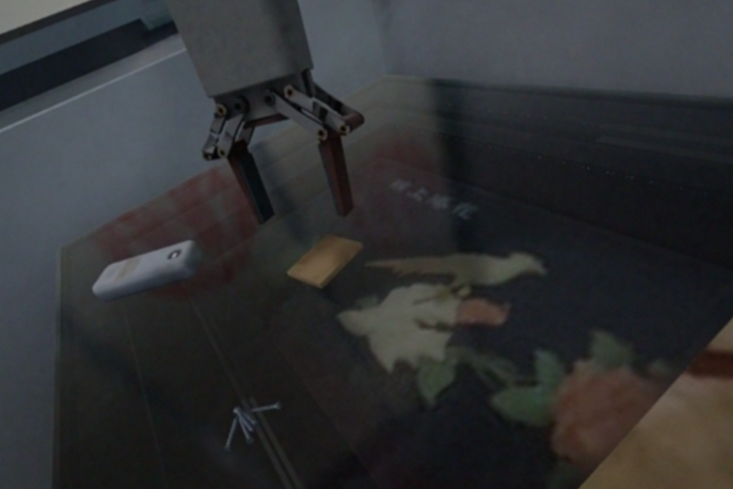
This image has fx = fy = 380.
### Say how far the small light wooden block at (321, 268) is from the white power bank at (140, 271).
~277 mm

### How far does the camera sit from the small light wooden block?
~453 mm

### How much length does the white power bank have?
~156 mm

